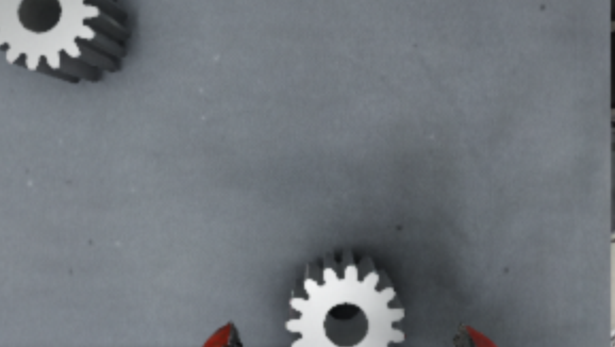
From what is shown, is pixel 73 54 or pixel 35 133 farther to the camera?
pixel 35 133

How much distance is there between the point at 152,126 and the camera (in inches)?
6.78

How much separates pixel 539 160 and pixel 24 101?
0.215 meters

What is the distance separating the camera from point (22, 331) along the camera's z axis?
0.580 ft

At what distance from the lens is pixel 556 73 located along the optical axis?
16.4 centimetres

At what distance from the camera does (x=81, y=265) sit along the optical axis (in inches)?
6.89

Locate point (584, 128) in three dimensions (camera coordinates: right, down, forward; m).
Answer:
(0.114, -0.019, 0.164)

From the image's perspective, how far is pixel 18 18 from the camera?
0.148 metres

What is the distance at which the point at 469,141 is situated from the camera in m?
0.166

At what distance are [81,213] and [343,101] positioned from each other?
0.118 m

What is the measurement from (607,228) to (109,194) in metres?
0.205

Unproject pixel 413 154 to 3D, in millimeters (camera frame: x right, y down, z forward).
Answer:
(44, -8, 167)

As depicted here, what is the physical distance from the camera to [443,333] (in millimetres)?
168

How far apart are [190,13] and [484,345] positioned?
160 millimetres

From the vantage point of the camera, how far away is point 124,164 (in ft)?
0.568

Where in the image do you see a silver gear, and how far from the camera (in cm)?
(362,335), 14.7 cm
